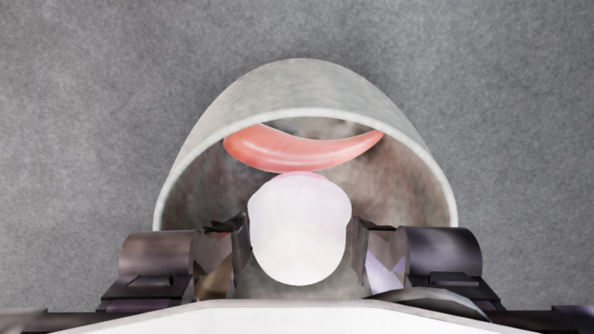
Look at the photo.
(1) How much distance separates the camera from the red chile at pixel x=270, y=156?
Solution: 218 millimetres
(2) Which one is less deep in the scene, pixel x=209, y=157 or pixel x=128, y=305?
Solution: pixel x=128, y=305
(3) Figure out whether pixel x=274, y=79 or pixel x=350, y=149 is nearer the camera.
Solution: pixel x=274, y=79
